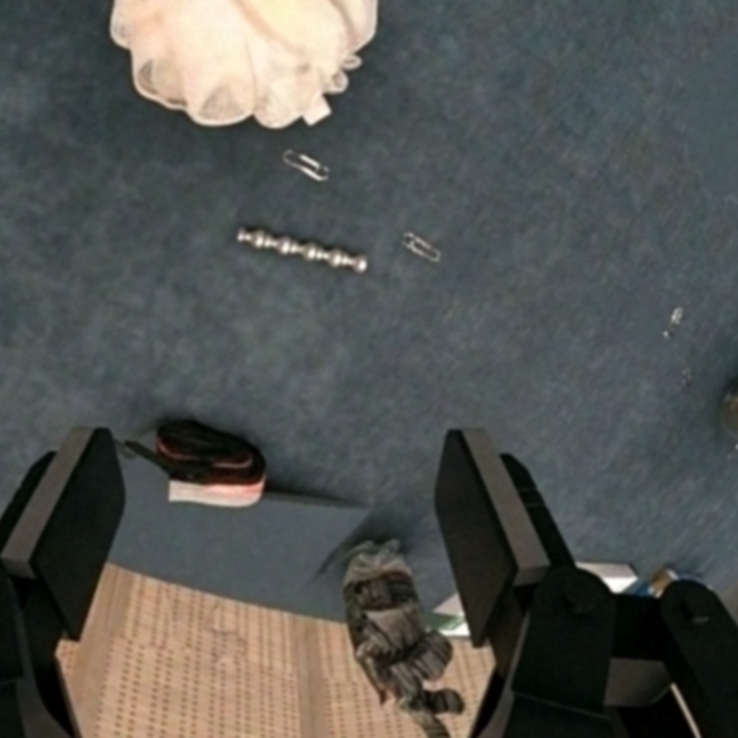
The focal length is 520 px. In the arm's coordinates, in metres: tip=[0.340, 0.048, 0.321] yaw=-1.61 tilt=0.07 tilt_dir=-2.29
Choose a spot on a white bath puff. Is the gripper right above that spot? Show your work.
White bath puff: at (289, 17)
Spot straight below the gripper: (269, 196)
Offset right in the picture ≈ 0.008 m
Offset up in the picture ≈ 0.096 m
Picture right, in the arm's axes = (cos(yaw), sin(yaw)) = (cos(-1.61), sin(-1.61)) = (-0.039, -0.999)
Picture up, in the arm's axes = (-sin(yaw), cos(yaw)) = (0.999, -0.039)
Move = offset right × picture right + offset up × picture up = 0.008 × (-0.039, -0.999) + 0.096 × (0.999, -0.039) = (0.096, -0.012) m
Goal = tip + move = (0.340, 0.048) + (0.096, -0.012) = (0.436, 0.036) m
Length of the move = √(0.096² + (-0.012)²) = 0.097 m
Lined up (within 0.02 m)? 0.097 ≥ 0.02, so no
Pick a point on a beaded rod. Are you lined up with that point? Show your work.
Beaded rod: at (307, 252)
Spot straight below the gripper: (269, 196)
Offset right in the picture ≈ 0.021 m
Offset up in the picture ≈ -0.032 m
Picture right, in the arm's axes = (cos(yaw), sin(yaw)) = (cos(-1.61), sin(-1.61)) = (-0.039, -0.999)
Picture up, in the arm's axes = (-sin(yaw), cos(yaw)) = (0.999, -0.039)
Move = offset right × picture right + offset up × picture up = 0.021 × (-0.039, -0.999) + (-0.032) × (0.999, -0.039) = (-0.033, -0.020) m
Goal = tip + move = (0.340, 0.048) + (-0.033, -0.020) = (0.307, 0.028) m
Length of the move = √((-0.033)² + (-0.020)²) = 0.039 m
Lined up (within 0.02 m)? 0.039 ≥ 0.02, so no
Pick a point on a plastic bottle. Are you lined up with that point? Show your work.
Plastic bottle: at (354, 571)
Spot straight below the gripper: (269, 196)
Offset right in the picture ≈ 0.067 m
Offset up in the picture ≈ -0.326 m
Picture right, in the arm's axes = (cos(yaw), sin(yaw)) = (cos(-1.61), sin(-1.61)) = (-0.039, -0.999)
Picture up, in the arm's axes = (-sin(yaw), cos(yaw)) = (0.999, -0.039)
Move = offset right × picture right + offset up × picture up = 0.067 × (-0.039, -0.999) + (-0.326) × (0.999, -0.039) = (-0.328, -0.054) m
Goal = tip + move = (0.340, 0.048) + (-0.328, -0.054) = (0.012, -0.006) m
Length of the move = √((-0.328)² + (-0.054)²) = 0.332 m
Lined up (within 0.02 m)? 0.332 ≥ 0.02, so no
